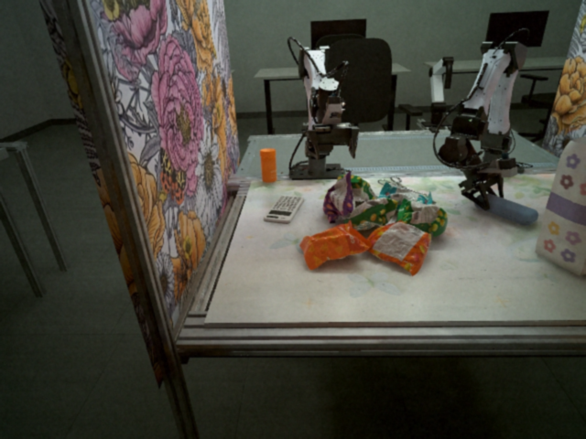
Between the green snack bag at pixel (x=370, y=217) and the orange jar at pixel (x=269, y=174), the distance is forty-eight centimetres.
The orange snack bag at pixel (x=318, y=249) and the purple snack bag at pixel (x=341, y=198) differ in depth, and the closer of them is the orange snack bag.
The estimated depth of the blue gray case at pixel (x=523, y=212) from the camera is ninety-nine centimetres.
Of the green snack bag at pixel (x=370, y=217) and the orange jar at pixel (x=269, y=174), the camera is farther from the orange jar.
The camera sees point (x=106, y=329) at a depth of one hundred eighty-one centimetres.
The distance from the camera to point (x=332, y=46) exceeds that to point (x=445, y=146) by one hundred fifty-six centimetres.
